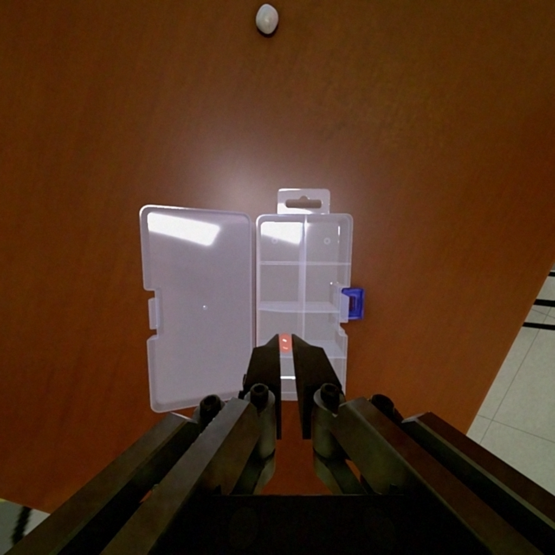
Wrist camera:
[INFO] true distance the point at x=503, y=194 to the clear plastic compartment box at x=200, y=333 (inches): 10.2
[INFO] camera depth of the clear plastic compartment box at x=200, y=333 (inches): 5.3
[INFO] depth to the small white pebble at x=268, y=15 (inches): 5.1
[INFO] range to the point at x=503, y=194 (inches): 5.8
